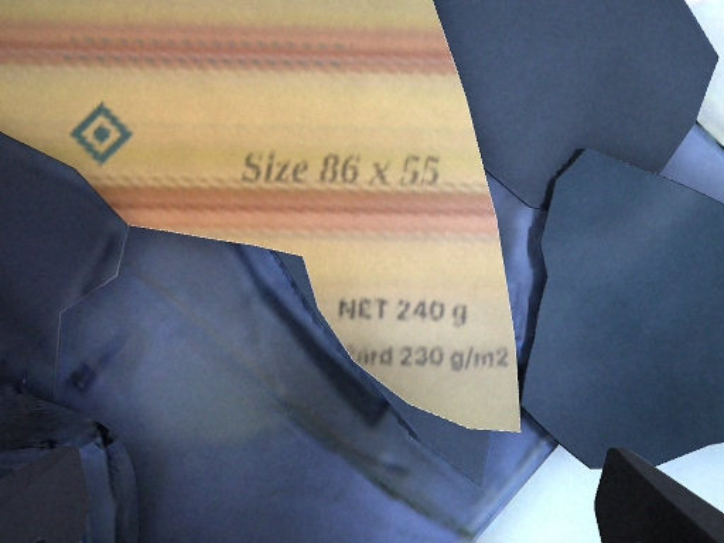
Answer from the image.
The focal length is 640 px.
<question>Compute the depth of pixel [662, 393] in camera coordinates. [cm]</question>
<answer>20.8 cm.</answer>
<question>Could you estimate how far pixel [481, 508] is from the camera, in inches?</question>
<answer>8.2 in.</answer>
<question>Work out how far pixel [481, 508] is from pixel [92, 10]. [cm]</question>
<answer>20.0 cm.</answer>
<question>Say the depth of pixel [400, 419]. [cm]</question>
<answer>20.7 cm.</answer>
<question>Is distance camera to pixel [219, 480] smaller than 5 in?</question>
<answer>Nope.</answer>
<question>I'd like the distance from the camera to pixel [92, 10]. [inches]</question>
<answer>7.8 in.</answer>
